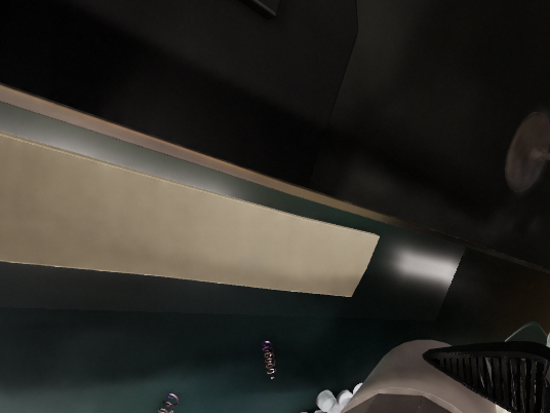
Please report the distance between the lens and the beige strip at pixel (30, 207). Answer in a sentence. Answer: I'd estimate 13.5 centimeters.
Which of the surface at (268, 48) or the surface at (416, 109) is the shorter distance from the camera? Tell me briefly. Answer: Going with the surface at (268, 48).
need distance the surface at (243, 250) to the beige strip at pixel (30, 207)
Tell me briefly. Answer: Somewhere around 7.4 centimeters.
